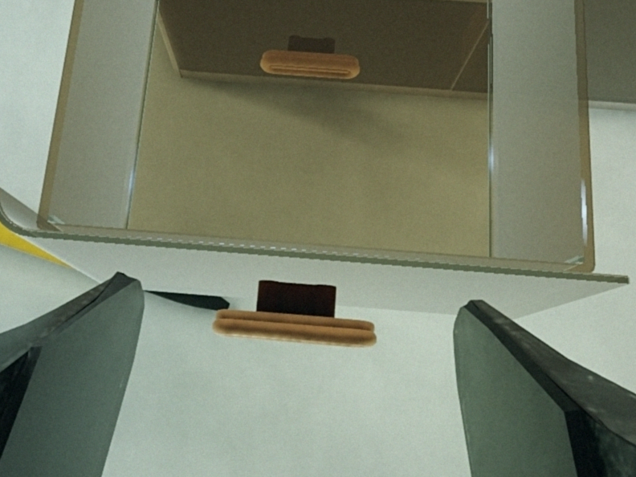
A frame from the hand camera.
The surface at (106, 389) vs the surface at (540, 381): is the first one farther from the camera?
Yep
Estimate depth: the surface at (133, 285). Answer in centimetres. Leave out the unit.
14.1
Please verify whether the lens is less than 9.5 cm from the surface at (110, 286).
Nope
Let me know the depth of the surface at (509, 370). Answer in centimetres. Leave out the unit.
11.2
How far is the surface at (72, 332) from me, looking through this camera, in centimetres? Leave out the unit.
10.4
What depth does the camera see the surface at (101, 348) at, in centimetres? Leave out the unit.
12.1
